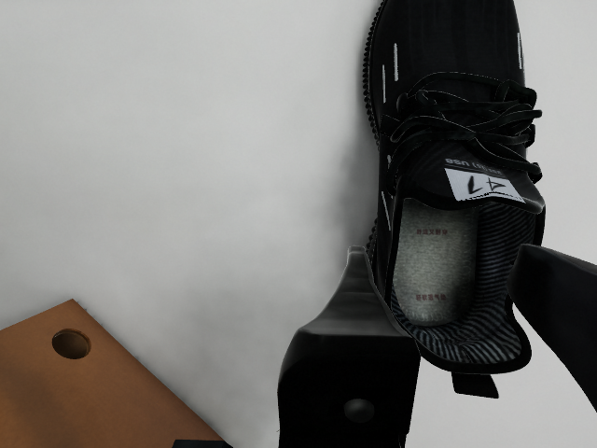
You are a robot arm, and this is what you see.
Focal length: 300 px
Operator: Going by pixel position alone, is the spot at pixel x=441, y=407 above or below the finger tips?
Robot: Below.
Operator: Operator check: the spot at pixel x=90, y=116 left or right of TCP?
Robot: left
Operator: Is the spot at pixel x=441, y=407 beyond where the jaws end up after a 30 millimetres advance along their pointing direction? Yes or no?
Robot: Yes.
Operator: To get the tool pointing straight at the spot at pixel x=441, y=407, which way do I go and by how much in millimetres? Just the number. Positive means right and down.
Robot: (60, 175)
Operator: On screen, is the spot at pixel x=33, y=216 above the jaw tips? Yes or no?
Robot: Yes.
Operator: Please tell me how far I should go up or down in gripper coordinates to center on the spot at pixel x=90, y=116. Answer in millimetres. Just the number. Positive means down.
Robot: -44
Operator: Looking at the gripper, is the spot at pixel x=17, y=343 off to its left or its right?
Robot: left
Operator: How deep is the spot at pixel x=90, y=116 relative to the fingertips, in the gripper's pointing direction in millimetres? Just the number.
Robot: 144
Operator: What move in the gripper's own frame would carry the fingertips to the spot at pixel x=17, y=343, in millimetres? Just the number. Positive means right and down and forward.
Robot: (-244, 92, 38)
